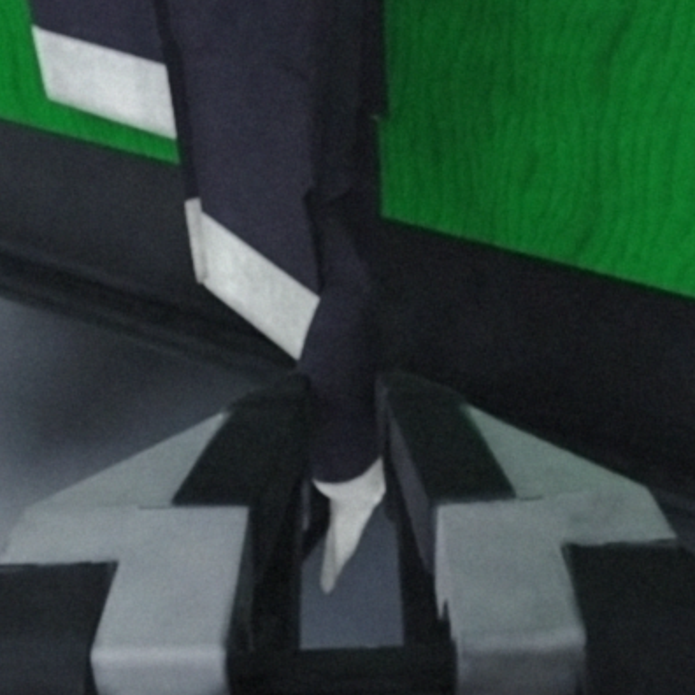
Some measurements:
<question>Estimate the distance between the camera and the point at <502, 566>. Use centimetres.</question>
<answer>about 8.7 cm</answer>
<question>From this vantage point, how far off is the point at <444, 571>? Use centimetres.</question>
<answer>about 9.1 cm</answer>
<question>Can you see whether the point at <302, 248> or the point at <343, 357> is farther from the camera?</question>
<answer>the point at <302, 248></answer>
